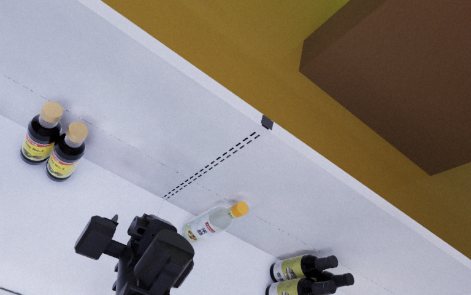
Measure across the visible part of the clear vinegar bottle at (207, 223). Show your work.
True size ≈ 6.4 cm
Opposite edges: (203, 213), (213, 235)
Size in pixels = √((213 − 203)² + (235 − 213)²) = 24 px
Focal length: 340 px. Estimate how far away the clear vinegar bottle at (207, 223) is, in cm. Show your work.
Distance from the camera = focal length × true size ÷ size in pixels = 340 × 6.4 ÷ 24 = 90.7 cm
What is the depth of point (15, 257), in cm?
73.9
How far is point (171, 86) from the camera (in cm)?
63.2
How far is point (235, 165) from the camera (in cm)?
78.2
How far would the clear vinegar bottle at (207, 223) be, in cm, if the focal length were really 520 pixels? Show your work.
Distance from the camera = focal length × true size ÷ size in pixels = 520 × 6.4 ÷ 24 = 138.7 cm
